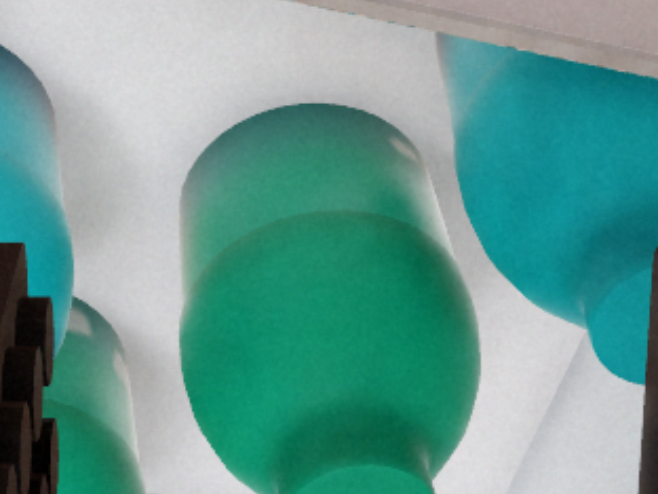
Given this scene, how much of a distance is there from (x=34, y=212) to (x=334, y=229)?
0.082 ft

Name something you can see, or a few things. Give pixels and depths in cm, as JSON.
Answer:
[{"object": "small green container", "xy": [325, 336], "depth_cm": 18.0}]

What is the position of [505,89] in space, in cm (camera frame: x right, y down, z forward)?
(1.4, -1.2, 17.8)

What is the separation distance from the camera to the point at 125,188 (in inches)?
8.14

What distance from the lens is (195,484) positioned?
0.232m

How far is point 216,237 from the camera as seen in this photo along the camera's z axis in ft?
0.632

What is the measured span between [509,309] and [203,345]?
0.147 ft

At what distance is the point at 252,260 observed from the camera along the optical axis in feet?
0.610

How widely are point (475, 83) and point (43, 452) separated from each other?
0.108 metres

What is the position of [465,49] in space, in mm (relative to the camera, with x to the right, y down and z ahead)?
(11, -16, 188)

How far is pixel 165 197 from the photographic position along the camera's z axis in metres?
0.208

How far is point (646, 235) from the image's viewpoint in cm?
16.8

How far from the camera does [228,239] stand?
0.626ft

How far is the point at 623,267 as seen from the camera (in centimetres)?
16.7
